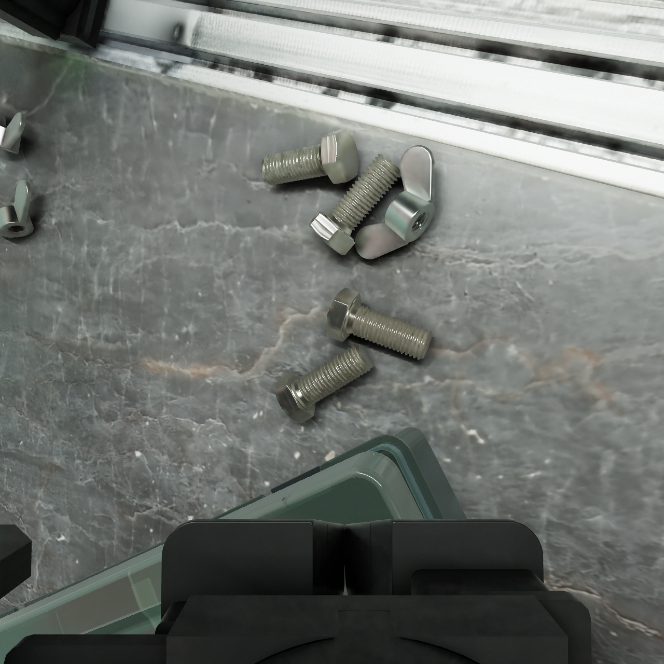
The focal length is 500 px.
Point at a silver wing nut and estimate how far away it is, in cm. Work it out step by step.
Position in the image: (405, 208)
Edges: (376, 257), (434, 158)
Size in the image = √((434 − 376)² + (257 − 158)²) = 115 px
True size ≈ 5.0 cm
Distance from the camera = focal length × true size ÷ size in the image = 500 × 5.0 ÷ 115 = 21.7 cm
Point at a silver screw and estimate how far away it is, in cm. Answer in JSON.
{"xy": [324, 161], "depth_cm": 22.8}
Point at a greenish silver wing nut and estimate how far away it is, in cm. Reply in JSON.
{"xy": [21, 224], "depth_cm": 33.0}
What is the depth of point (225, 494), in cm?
28.2
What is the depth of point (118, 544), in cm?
31.6
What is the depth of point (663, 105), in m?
0.197
